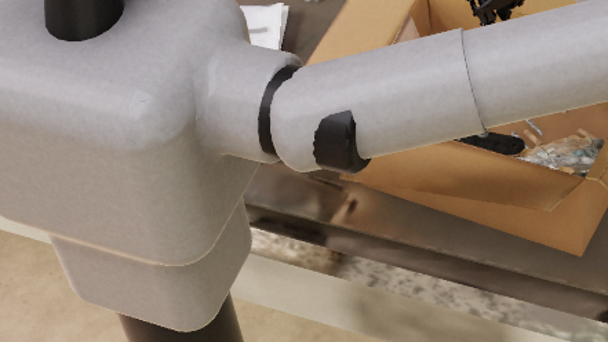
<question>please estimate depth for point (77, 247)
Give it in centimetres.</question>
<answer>124.5</answer>
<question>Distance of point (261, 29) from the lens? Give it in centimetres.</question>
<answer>175.4</answer>
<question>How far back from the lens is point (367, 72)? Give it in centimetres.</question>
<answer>101.3</answer>
